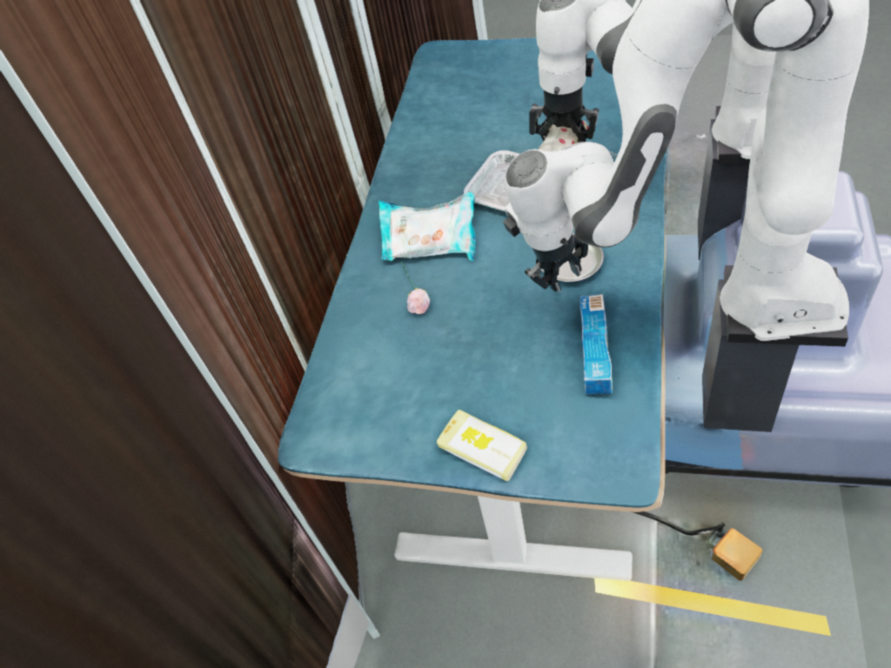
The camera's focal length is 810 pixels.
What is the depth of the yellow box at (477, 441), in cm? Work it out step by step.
True span ≈ 15.1 cm
Opposite edges: (446, 426), (519, 462)
Span in pixels = √((519 - 446)² + (462 - 426)²) = 81 px
Distance from the camera = focal length · true span / span in pixels = 810 · 15.1 / 81 = 151.0 cm
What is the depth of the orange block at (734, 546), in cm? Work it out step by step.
True span ≈ 9.3 cm
Opposite edges: (719, 566), (743, 535)
Span in pixels = √((743 - 719)² + (566 - 535)²) = 39 px
Distance from the camera = focal length · true span / span in pixels = 810 · 9.3 / 39 = 193.2 cm
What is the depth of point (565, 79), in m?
1.51
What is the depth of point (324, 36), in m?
1.81
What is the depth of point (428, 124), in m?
2.04
